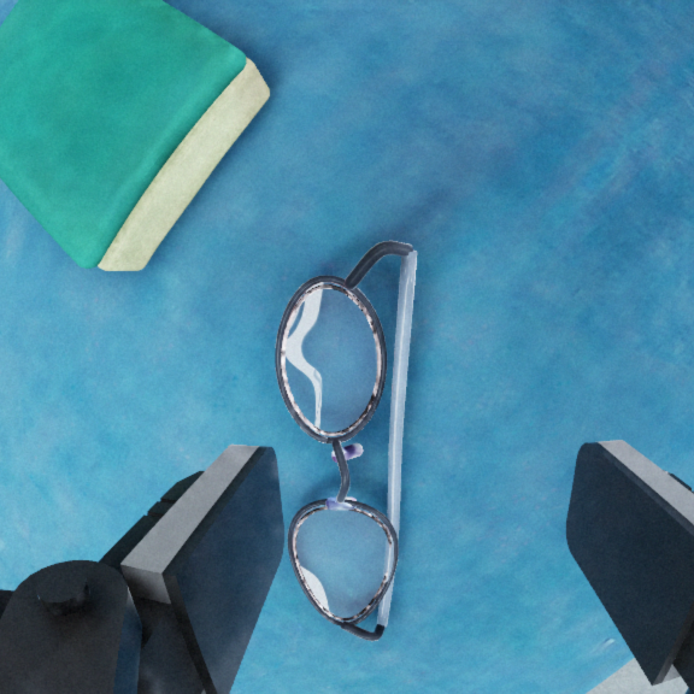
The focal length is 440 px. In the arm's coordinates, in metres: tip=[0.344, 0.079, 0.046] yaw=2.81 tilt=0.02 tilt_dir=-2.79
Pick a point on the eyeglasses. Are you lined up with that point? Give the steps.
Eyeglasses: pixel (347, 583)
Going straight down, the gripper lands at: (411, 401)
Gap right in the picture ≈ -0.022 m
Gap up in the picture ≈ -0.066 m
Picture right, in the arm's axes = (cos(yaw), sin(yaw)) = (cos(2.81), sin(2.81)) = (-0.946, 0.326)
Picture up, in the arm's axes = (-sin(yaw), cos(yaw)) = (-0.326, -0.946)
Move = gap right · picture right + gap up · picture up = -0.022 · (-0.946, 0.326) + (-0.066) · (-0.326, -0.946) = (0.042, 0.055) m
New position = tip + move = (0.344, 0.079) + (0.042, 0.055) = (0.386, 0.134) m
Distance to move = √(0.042² + 0.055²) = 0.069 m
Lined up (within 0.02 m)? 0.069 ≥ 0.02, so no
